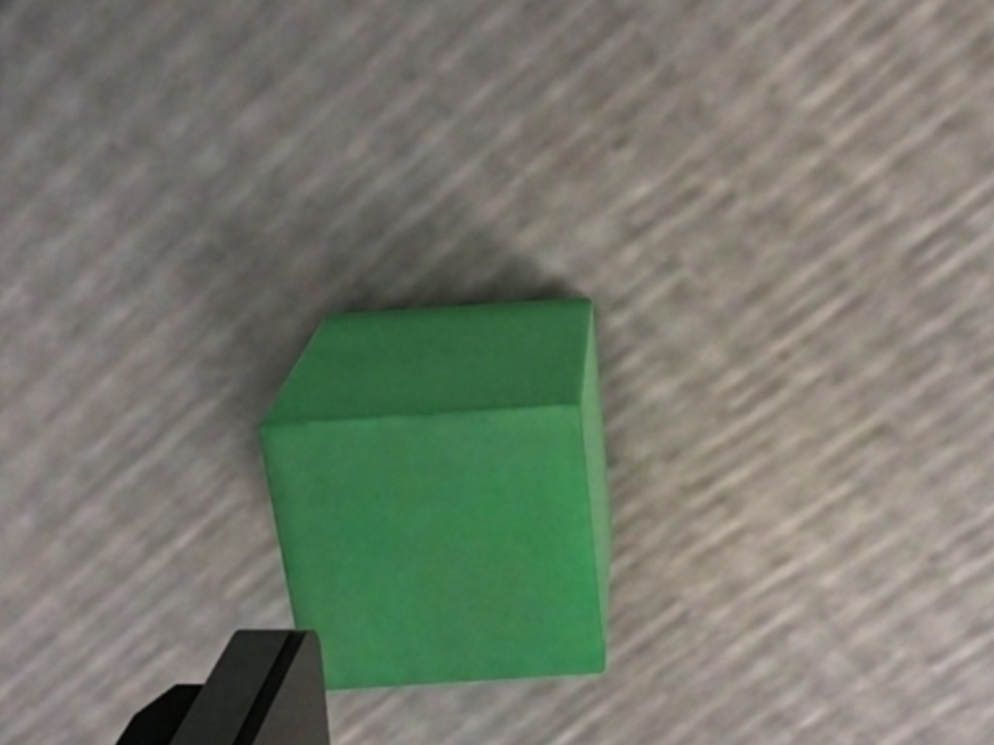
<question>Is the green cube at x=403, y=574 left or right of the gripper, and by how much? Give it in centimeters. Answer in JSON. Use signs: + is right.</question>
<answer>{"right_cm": -5}</answer>
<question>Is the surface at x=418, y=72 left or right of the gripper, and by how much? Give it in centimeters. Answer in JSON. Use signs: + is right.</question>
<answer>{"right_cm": -5}</answer>
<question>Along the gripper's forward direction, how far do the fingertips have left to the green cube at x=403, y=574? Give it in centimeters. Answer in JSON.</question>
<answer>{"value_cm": 8}</answer>
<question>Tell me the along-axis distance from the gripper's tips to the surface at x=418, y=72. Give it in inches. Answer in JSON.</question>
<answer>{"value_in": 5}</answer>
